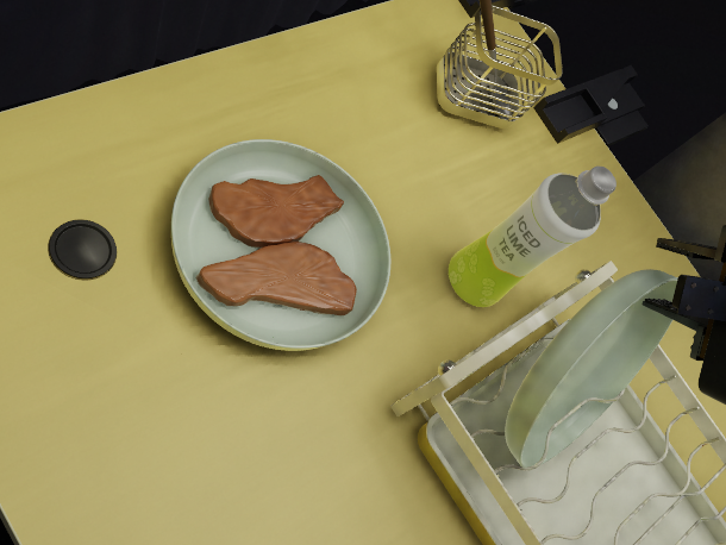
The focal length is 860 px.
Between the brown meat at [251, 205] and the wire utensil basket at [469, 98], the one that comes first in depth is the brown meat.
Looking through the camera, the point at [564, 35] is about 229.5 centimeters away.
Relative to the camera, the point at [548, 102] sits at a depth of 98.8 centimeters.
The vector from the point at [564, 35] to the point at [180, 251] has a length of 181.8 centimeters.
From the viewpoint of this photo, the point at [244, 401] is 71.1 centimeters away.
